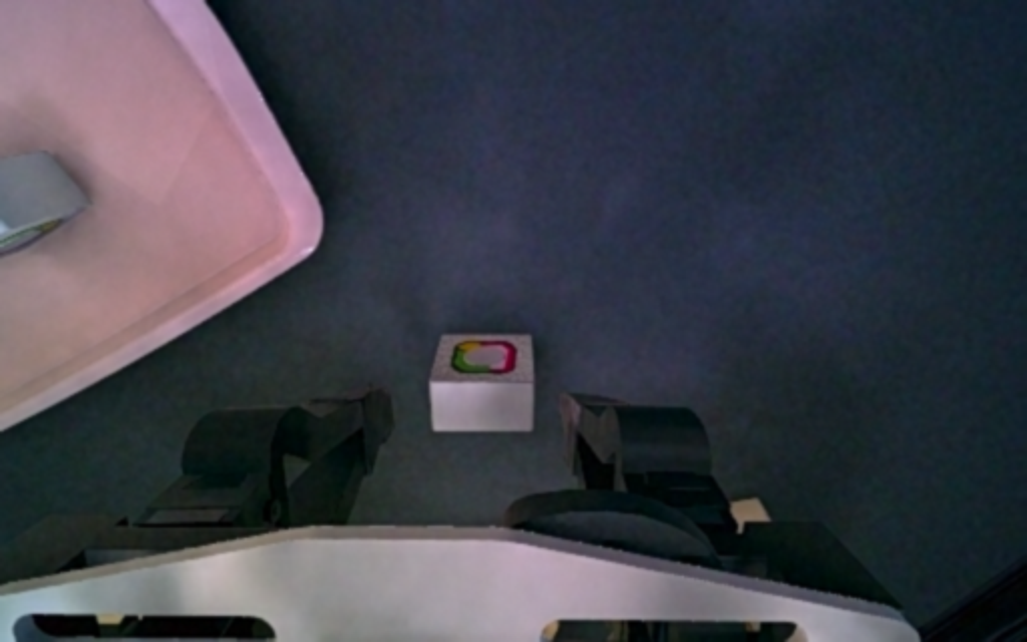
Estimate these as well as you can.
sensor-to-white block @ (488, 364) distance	197mm
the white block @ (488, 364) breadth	36mm
